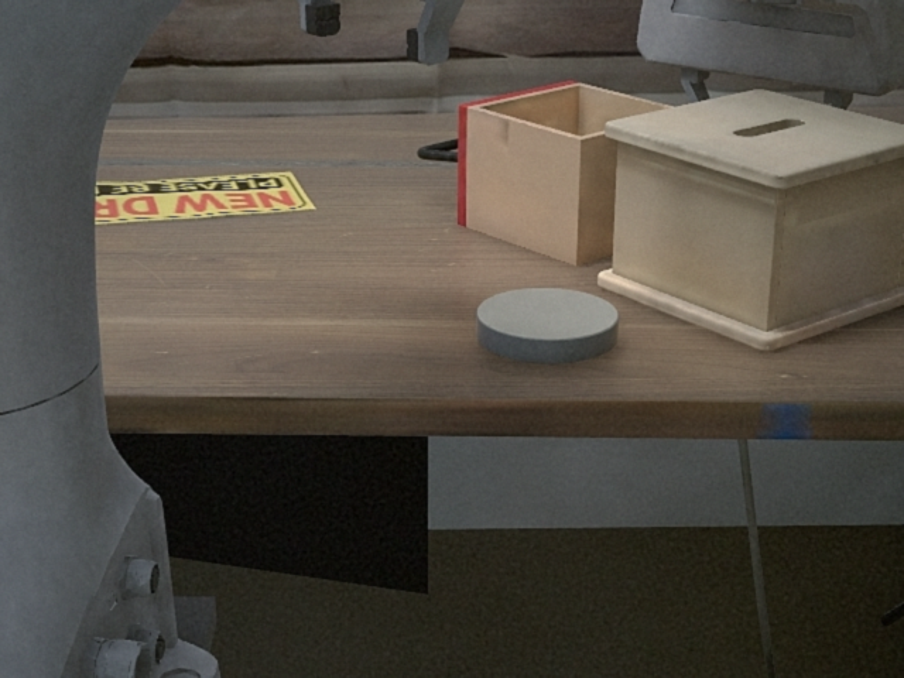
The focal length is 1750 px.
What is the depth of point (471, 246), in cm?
123.1
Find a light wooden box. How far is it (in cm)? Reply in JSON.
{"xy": [794, 263], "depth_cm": 105.3}
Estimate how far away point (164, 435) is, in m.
1.869
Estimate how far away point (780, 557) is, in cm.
260.1
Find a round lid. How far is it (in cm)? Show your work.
Location: (585, 317)
Edge pixels: (476, 325), (618, 325)
Size in the image = 618 − 476 = 142 px
True size ≈ 8.5 cm
Depth = focal length × true size / size in the image = 1750 × 8.5 / 142 = 104.8 cm
